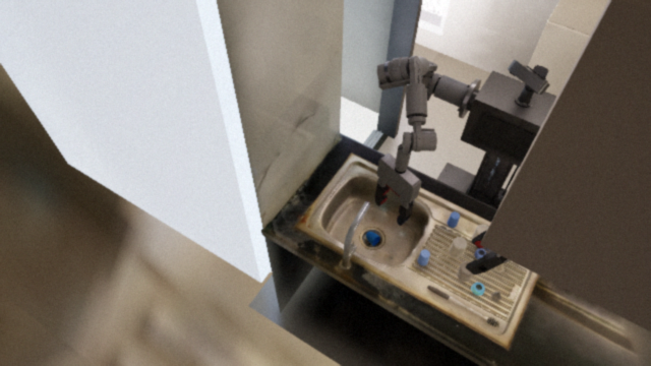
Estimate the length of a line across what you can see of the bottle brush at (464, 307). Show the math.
Actual span: about 28.4 cm
Edge pixels: (427, 287), (499, 325)
Span in the image = sqrt((499 - 427)^2 + (325 - 287)^2) = 81 px
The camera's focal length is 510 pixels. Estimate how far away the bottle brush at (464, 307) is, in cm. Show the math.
Distance from the camera = focal length * actual span / span in the image = 510 * 28.4 / 81 = 178.8 cm
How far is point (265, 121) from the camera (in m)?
1.671
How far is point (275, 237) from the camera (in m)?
2.061
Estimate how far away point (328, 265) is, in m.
1.991
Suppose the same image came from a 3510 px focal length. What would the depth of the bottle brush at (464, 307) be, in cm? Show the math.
Distance from the camera = focal length * actual span / span in the image = 3510 * 28.4 / 81 = 1230.7 cm
